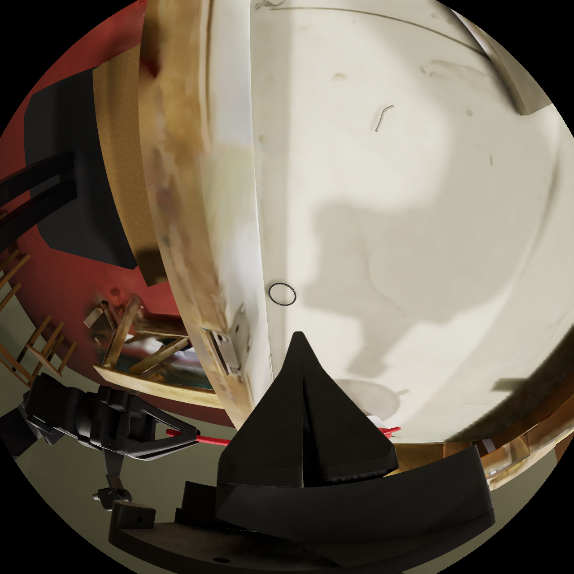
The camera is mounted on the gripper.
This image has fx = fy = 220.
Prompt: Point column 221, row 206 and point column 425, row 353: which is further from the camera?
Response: Point column 425, row 353.

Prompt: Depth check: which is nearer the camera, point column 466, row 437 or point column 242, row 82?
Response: Point column 242, row 82.

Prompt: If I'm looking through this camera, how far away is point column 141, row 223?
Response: ~300 millimeters.

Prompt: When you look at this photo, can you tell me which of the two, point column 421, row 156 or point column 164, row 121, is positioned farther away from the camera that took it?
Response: Point column 421, row 156.

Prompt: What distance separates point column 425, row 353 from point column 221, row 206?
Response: ~174 millimeters.

